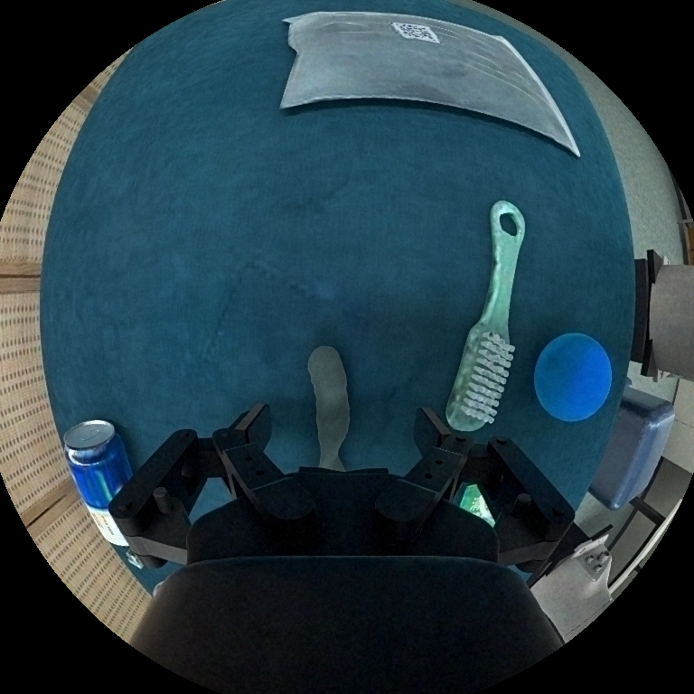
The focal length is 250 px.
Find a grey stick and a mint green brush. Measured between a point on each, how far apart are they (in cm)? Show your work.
Grey stick: pixel (326, 377), depth ≈ 13.9 cm
Mint green brush: pixel (476, 359), depth ≈ 15.1 cm
Offset across the image ≈ 9.6 cm
Depth offset = 15.1 - 13.9 = 1.2 cm
Straight-line distance = √(offset across the image² + depth offset²) = √(9.6² + 1.2²) = 9.7 cm
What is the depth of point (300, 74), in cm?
11.3
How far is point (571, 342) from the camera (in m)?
0.12
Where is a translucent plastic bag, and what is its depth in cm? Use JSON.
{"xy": [365, 70], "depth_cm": 10.7}
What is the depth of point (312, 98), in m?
0.12
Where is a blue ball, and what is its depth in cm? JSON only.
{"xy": [576, 364], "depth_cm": 11.2}
